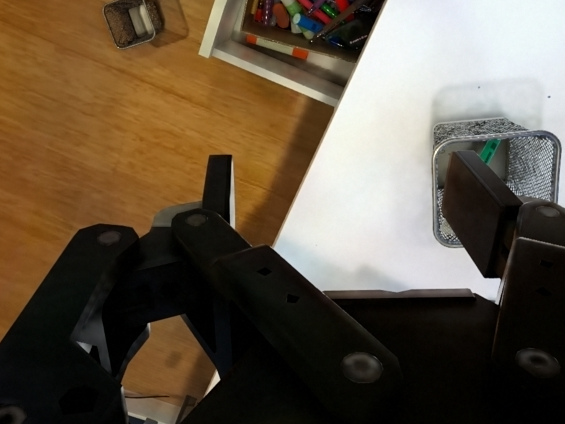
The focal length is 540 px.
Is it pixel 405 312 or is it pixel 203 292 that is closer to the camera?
pixel 405 312

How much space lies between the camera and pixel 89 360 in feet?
0.272

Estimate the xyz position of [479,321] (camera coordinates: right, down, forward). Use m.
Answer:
(0.035, 0.019, 0.096)

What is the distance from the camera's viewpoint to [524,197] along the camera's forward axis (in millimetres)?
144

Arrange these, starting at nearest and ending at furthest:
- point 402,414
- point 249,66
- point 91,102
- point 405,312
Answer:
point 402,414 < point 405,312 < point 249,66 < point 91,102

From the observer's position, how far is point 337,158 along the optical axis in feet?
1.879

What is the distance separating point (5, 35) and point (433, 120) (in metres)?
1.185

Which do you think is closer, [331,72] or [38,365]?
[38,365]

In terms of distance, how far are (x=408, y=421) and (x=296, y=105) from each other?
1254 millimetres

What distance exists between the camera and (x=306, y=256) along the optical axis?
24.57 inches

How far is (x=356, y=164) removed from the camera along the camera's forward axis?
57.2 centimetres

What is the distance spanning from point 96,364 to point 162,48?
129.5 centimetres

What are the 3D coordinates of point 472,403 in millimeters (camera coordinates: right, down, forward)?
(27, 28, 79)

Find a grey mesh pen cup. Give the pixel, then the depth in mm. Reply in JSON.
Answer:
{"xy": [474, 136], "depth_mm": 435}

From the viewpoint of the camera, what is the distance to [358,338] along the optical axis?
3.22 inches

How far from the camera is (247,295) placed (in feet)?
0.301

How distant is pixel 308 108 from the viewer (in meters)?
1.297

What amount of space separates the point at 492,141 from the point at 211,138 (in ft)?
3.051
